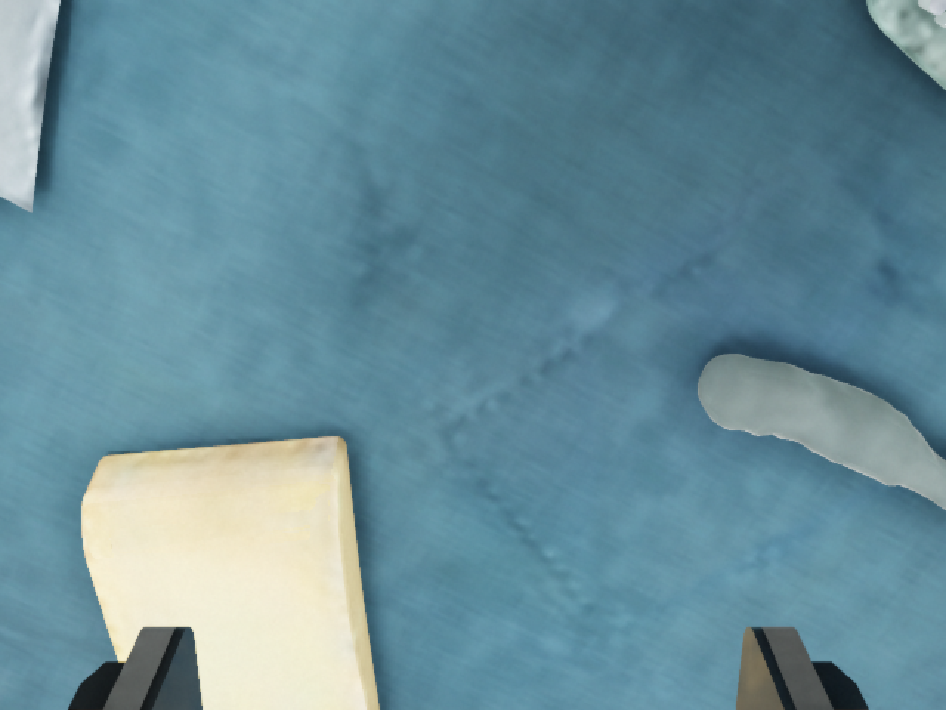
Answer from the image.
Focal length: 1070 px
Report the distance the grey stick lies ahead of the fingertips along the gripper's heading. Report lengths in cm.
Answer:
10
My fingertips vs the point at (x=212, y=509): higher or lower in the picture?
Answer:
lower
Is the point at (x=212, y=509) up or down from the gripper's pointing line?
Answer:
down
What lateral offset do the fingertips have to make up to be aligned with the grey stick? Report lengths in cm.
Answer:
right by 9
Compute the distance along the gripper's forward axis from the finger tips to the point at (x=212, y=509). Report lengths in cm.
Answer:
10
